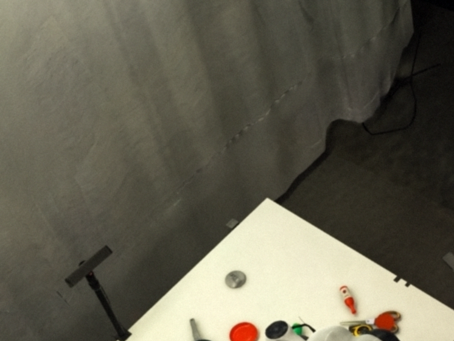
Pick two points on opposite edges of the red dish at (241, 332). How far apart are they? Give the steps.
Actual span ≈ 9.4 cm
Edge pixels: (229, 334), (257, 334)
Span in pixels = 257 − 229 = 28 px
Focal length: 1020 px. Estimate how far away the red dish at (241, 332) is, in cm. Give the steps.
Distance = focal length × actual span / span in pixels = 1020 × 9.4 / 28 = 342.4 cm
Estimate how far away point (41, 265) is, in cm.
361.5
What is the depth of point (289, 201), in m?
4.761
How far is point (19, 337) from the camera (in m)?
3.690
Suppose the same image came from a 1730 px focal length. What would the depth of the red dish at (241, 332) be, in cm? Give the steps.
Distance = focal length × actual span / span in pixels = 1730 × 9.4 / 28 = 580.8 cm
